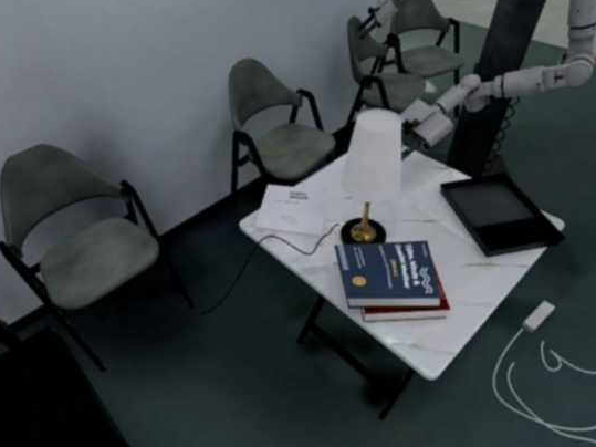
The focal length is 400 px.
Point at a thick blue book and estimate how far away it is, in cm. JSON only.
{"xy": [412, 268], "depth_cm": 100.2}
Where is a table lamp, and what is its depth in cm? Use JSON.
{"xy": [379, 168], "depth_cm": 93.2}
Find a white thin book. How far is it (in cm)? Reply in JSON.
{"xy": [309, 218], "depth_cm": 124.8}
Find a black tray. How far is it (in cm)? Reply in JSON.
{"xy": [505, 230], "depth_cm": 116.6}
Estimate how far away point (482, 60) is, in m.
1.57
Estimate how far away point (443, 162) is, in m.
2.15
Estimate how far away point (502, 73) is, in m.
1.53
